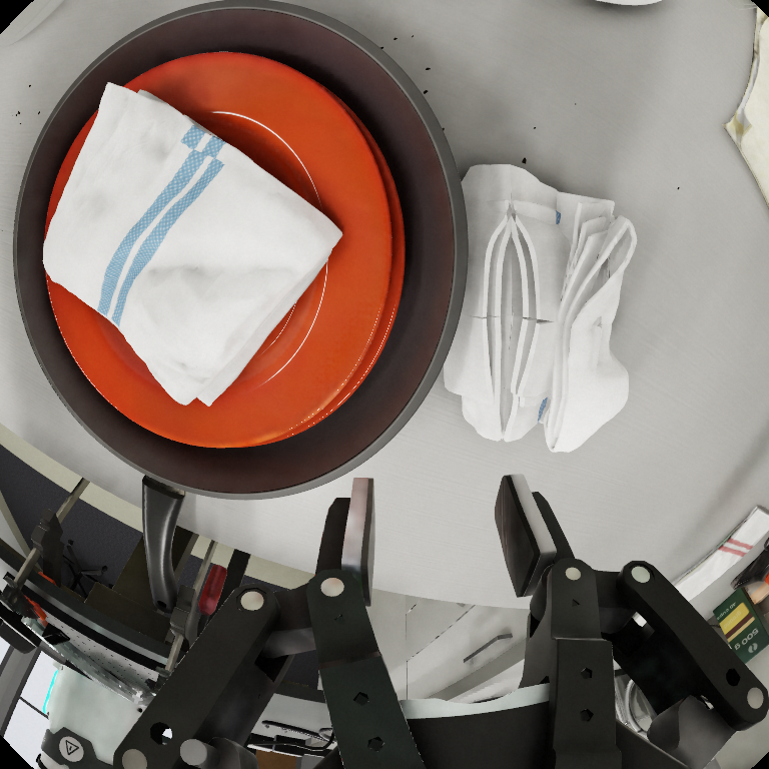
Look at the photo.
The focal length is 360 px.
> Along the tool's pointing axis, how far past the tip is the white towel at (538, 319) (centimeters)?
Around 8.0cm.
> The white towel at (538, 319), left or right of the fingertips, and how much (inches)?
2.4in right.
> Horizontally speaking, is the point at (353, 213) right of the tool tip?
No.
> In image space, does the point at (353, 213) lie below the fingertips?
No.
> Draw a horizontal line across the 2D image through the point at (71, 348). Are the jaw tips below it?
Yes.
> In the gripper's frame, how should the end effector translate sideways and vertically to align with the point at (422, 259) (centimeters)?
0.1cm right / 6.7cm up.
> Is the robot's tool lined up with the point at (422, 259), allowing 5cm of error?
No.
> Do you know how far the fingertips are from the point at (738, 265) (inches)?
Around 12.8in.
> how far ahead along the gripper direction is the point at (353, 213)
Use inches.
Around 3.8in.
